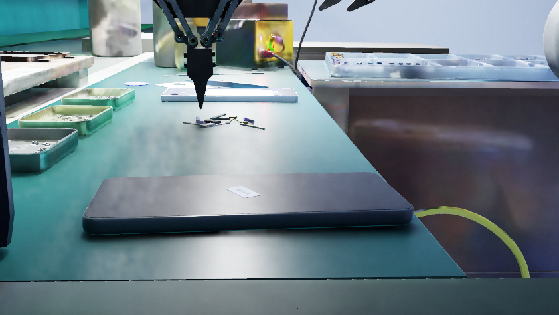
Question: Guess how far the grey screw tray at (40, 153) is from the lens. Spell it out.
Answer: three hundred ninety-three millimetres

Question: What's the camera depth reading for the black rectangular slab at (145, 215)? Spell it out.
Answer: two hundred eighty-five millimetres

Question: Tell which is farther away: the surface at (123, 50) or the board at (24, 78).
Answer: the surface at (123, 50)

